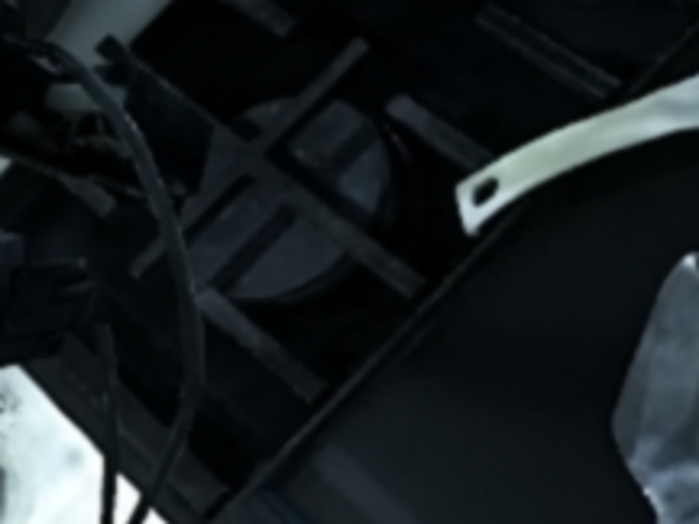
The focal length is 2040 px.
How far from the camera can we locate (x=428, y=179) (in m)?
0.95

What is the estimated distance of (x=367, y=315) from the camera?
3.045 feet

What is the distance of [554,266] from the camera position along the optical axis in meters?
0.83

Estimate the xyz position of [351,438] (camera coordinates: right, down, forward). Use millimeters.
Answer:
(0, 71, 829)

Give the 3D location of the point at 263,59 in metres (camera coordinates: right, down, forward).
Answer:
(-0.044, -0.103, 1.038)

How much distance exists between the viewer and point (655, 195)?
0.83 m

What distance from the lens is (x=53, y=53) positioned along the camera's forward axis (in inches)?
23.59

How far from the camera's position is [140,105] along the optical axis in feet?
2.17

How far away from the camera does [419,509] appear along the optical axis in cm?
79.9

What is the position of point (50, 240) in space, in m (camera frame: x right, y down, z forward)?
(-0.150, -0.010, 1.019)

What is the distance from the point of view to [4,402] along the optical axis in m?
0.94

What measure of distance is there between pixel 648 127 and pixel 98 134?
26.2 cm

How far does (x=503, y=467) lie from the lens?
0.79 m
